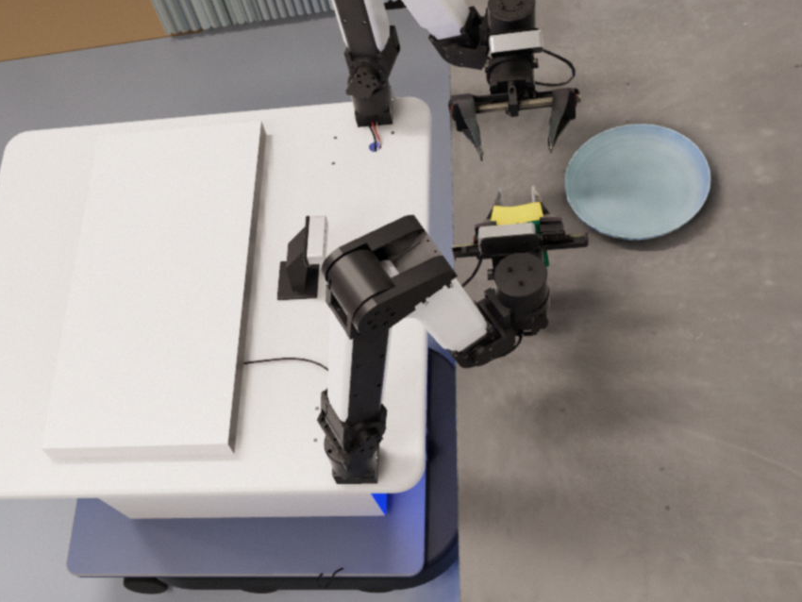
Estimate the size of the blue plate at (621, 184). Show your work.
True size ≈ 19.7 cm
Opposite edges: (564, 181), (710, 181)
Apparent size = 710 - 564 = 146 px
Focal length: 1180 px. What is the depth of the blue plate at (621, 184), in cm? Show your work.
Distance = focal length · true size / apparent size = 1180 · 19.7 / 146 = 159.2 cm
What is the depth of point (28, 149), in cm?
197.8
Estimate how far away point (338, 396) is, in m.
1.382
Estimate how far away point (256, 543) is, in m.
2.208
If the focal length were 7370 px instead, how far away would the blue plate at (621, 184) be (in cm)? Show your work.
Distance = focal length · true size / apparent size = 7370 · 19.7 / 146 = 994.4 cm
